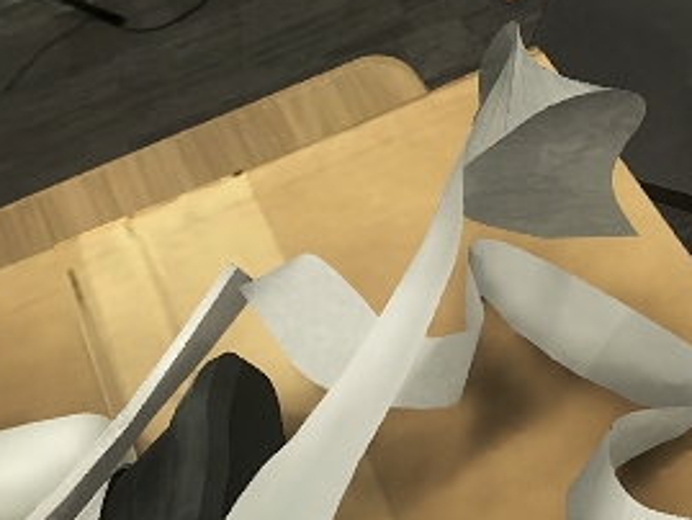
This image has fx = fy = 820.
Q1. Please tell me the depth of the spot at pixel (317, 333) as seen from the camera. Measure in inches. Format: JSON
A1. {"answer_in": 9.2}

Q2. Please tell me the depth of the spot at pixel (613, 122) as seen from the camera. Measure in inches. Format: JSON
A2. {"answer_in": 7.6}

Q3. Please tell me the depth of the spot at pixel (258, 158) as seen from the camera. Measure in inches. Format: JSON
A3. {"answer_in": 25.8}

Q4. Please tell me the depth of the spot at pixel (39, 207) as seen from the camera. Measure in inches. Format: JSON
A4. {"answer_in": 26.0}

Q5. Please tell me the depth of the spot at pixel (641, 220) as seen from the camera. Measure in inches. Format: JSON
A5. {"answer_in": 11.9}

